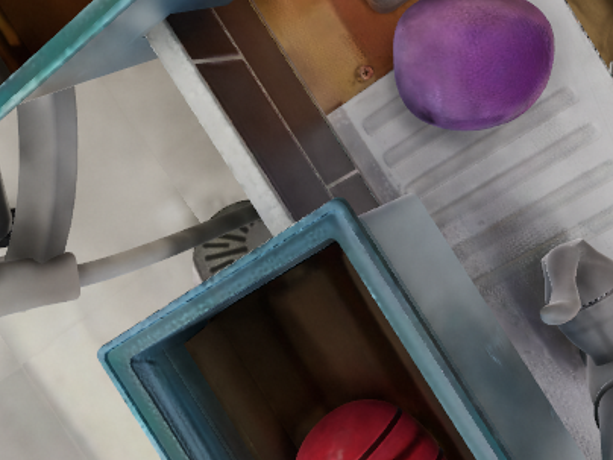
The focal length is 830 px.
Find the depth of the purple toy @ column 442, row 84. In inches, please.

12.7 inches

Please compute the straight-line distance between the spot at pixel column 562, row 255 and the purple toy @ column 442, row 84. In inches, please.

3.1 inches

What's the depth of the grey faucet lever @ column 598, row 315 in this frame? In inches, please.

12.5 inches

